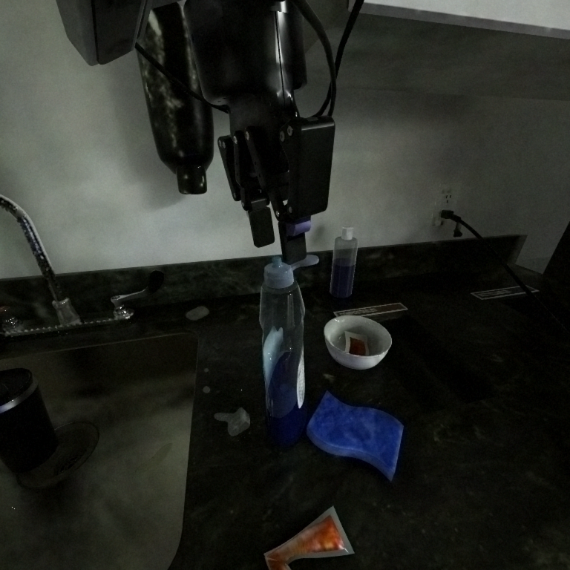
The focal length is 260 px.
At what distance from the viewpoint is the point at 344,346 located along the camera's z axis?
493mm

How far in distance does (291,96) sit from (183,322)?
1.695 ft

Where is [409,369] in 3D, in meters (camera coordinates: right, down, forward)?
(0.347, 0.235, 0.712)

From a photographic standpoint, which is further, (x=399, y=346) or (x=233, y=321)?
(x=399, y=346)

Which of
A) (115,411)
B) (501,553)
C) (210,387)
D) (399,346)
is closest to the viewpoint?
(501,553)

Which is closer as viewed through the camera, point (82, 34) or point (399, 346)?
point (82, 34)

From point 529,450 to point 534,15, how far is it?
50.2 centimetres

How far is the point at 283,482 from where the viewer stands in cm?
29.6

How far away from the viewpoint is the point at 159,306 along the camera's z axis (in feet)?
2.082

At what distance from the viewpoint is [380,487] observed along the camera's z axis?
291 mm

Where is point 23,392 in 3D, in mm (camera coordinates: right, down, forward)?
(-412, 169, 402)

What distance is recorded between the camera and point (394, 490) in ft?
0.949

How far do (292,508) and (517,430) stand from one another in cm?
32.5

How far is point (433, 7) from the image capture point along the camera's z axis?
0.244 metres

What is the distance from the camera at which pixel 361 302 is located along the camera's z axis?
2.142ft

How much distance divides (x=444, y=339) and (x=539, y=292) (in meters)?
0.423

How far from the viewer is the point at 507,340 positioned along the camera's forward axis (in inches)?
20.50
